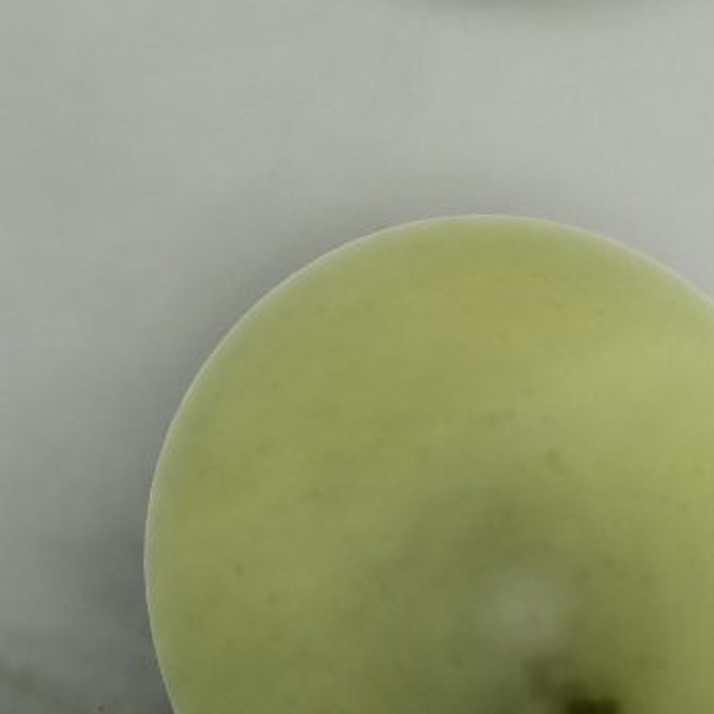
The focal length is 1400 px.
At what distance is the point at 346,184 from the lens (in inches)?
7.03

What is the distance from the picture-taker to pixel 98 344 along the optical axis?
177 millimetres

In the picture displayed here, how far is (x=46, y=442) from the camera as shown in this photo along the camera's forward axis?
177 mm

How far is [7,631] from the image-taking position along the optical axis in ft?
0.588

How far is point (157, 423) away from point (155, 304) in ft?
0.048

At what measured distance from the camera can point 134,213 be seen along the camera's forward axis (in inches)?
6.90

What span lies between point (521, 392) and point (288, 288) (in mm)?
32

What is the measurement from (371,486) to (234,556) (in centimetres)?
1.4

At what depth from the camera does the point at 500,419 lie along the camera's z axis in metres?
0.115

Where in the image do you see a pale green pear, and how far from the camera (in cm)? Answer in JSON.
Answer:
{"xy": [436, 598], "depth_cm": 11.0}

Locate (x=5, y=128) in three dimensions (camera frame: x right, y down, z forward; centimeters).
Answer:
(-4.0, -2.6, 17.2)

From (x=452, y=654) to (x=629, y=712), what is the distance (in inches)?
0.60

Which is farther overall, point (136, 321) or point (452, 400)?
point (136, 321)

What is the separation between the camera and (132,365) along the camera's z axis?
178mm

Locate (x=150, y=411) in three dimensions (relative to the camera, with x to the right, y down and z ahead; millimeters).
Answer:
(-25, 7, 179)

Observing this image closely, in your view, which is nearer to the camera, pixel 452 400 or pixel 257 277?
pixel 452 400

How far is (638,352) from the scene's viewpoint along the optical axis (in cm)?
12.0
